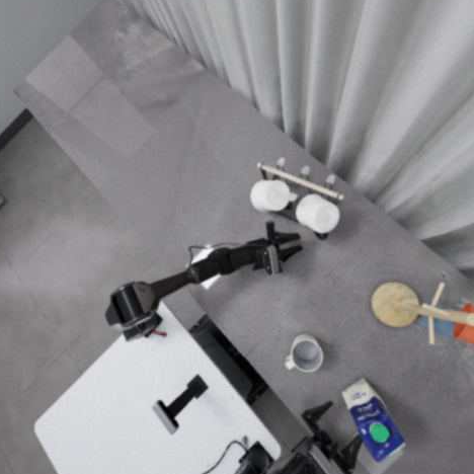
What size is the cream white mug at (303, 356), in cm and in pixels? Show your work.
True size ≈ 9.7 cm
Endpoints: (302, 370), (307, 334)
Size in pixels = sqrt((307 - 302)^2 + (370 - 334)^2) = 36 px
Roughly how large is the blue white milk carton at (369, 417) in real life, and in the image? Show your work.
True size ≈ 19.1 cm
Endpoints: (350, 386), (391, 453)
Size in pixels = sqrt((391 - 350)^2 + (453 - 386)^2) = 79 px
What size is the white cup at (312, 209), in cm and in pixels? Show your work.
True size ≈ 11.9 cm
Endpoints: (301, 200), (333, 227)
Size in pixels = sqrt((333 - 301)^2 + (227 - 200)^2) = 42 px
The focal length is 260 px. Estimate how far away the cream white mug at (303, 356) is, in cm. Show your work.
Distance = focal length * true size / size in pixels = 260 * 9.7 / 36 = 70.1 cm
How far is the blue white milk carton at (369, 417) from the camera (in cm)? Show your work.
Distance = focal length * true size / size in pixels = 260 * 19.1 / 79 = 62.9 cm
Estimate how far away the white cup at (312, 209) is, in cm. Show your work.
Distance = focal length * true size / size in pixels = 260 * 11.9 / 42 = 73.7 cm
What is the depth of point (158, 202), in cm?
95.5
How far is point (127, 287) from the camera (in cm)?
62.2
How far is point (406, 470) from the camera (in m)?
0.682
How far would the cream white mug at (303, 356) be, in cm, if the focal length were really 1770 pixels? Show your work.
Distance = focal length * true size / size in pixels = 1770 * 9.7 / 36 = 476.9 cm
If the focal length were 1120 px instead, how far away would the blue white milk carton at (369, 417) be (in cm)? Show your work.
Distance = focal length * true size / size in pixels = 1120 * 19.1 / 79 = 270.8 cm
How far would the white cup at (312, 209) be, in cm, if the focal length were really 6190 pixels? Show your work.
Distance = focal length * true size / size in pixels = 6190 * 11.9 / 42 = 1753.8 cm
